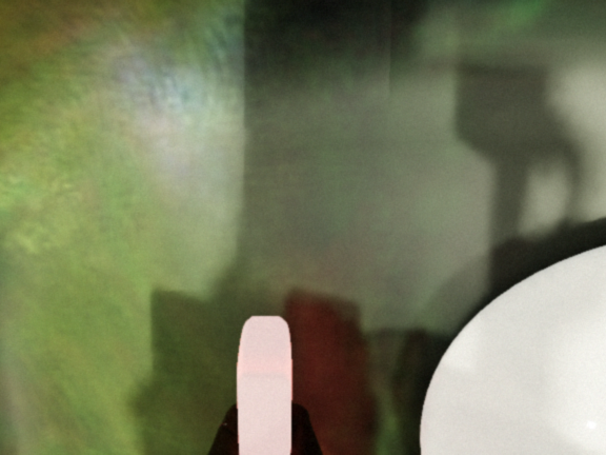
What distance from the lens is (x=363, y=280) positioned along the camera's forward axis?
9.4 cm

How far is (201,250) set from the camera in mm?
104

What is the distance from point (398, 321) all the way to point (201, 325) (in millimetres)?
57

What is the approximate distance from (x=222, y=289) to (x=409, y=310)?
51 mm

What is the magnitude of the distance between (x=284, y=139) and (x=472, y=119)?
41 mm

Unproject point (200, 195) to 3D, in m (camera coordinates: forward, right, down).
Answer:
(0.101, -0.029, -0.009)

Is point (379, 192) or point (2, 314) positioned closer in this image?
point (379, 192)

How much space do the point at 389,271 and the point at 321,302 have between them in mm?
20

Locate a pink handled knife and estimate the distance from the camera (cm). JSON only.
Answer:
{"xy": [264, 364], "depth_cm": 7.1}

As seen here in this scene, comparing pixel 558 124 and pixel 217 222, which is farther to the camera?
pixel 217 222

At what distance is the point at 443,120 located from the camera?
0.082 meters

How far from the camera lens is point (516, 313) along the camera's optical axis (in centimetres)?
7.5

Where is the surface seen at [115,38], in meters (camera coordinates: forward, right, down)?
(0.080, -0.043, -0.043)

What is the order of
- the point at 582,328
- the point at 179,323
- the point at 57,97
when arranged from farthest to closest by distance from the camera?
the point at 179,323 → the point at 57,97 → the point at 582,328

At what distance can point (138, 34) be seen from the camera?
0.263 feet

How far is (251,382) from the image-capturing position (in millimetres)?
67

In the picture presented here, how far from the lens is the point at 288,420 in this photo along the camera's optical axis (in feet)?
0.227

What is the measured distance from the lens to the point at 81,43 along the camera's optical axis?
0.262 feet
